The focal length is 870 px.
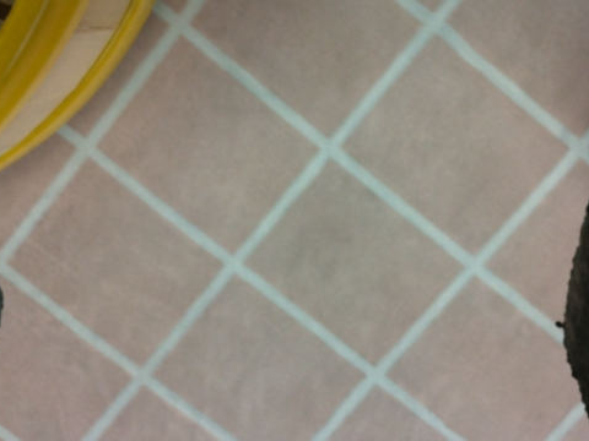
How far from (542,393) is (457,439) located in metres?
0.03

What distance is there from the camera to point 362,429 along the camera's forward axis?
0.23 meters

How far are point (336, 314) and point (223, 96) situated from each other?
0.06 metres

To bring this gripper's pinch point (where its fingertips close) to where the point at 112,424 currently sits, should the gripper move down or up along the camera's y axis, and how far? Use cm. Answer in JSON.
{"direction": "down", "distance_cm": 5.1}

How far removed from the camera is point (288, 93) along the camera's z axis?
0.700ft

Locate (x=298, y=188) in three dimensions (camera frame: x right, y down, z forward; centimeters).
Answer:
(0.1, -0.8, 21.8)

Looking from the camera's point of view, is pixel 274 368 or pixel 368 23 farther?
pixel 274 368

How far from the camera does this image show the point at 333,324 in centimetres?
22.6

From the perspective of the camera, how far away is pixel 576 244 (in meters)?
0.22

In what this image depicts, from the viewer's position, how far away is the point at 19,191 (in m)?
0.22

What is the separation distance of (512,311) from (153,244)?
0.09 metres

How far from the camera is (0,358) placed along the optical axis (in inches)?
9.15

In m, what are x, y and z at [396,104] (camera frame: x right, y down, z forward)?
(0.025, -0.028, 0.212)

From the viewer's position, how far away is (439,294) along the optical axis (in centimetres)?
22.2

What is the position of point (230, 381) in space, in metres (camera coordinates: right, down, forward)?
(-0.017, 0.043, 0.230)

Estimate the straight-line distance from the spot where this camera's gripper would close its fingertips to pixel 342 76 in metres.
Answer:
0.10

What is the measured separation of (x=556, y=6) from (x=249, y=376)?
0.398ft

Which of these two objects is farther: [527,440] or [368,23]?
[527,440]

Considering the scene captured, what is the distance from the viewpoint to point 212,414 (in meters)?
0.23

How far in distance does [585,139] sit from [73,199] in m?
0.13

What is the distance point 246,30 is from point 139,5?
0.03 meters

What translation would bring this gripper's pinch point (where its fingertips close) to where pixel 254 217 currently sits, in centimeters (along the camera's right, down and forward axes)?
(-0.8, -0.5, 9.6)

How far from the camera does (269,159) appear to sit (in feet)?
0.71

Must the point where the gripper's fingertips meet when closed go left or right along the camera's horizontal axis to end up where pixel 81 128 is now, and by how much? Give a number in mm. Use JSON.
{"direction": "left", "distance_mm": 51}
